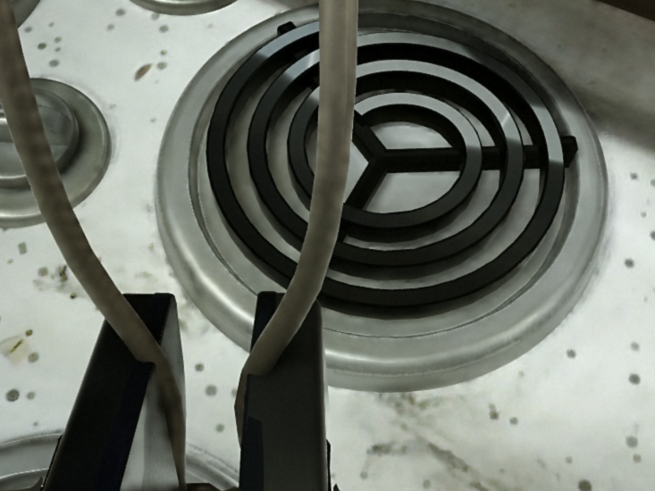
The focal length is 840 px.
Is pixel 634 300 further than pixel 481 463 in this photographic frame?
Yes

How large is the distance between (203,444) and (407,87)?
124 mm

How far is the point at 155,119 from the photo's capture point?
0.265 metres

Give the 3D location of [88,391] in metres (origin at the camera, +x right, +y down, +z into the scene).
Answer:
(-0.021, 0.013, 0.074)

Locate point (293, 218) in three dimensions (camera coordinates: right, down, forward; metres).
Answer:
(-0.009, -0.007, 0.229)

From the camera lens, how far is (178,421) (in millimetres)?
84

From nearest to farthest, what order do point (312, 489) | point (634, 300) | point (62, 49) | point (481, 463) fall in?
point (312, 489) → point (481, 463) → point (634, 300) → point (62, 49)

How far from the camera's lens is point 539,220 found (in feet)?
0.756

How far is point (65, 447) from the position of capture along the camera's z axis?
0.068 metres

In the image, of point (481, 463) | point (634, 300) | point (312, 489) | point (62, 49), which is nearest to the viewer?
point (312, 489)

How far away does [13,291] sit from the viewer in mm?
235

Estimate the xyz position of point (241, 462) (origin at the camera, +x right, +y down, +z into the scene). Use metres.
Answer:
(-0.007, 0.017, 0.067)

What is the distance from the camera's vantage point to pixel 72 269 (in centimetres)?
7.0

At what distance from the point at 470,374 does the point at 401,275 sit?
0.032 meters

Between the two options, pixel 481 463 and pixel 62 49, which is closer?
pixel 481 463

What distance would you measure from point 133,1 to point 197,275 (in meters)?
0.114

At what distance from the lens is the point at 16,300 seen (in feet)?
0.765

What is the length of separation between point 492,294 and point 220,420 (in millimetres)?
82

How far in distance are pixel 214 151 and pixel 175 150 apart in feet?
0.047

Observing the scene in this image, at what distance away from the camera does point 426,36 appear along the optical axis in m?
0.262

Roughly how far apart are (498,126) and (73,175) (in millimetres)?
126

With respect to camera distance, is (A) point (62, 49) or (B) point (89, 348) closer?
(B) point (89, 348)

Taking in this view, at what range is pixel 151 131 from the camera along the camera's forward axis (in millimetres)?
262
